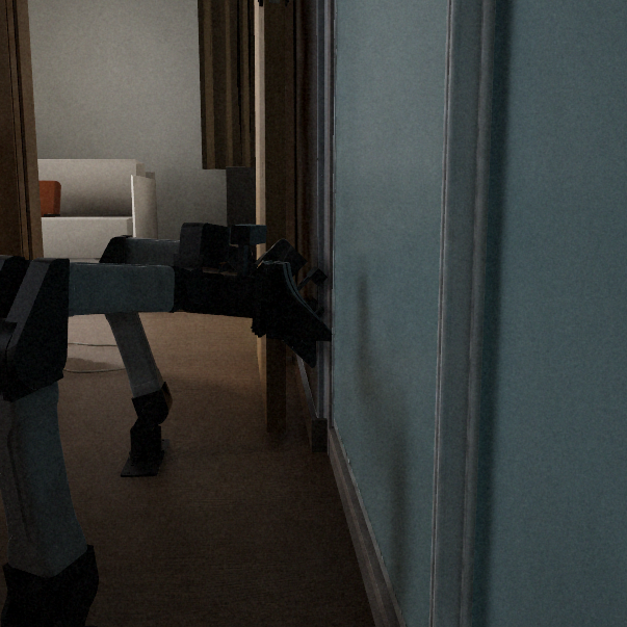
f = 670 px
Between the wooden door at (x=271, y=81) and point (x=414, y=390), the distance is 93.0 cm.
Looking through the camera, point (x=413, y=597) is about 64.3 cm away.
A straight line from point (x=243, y=315) to point (x=323, y=110) would be 58.2 cm long.
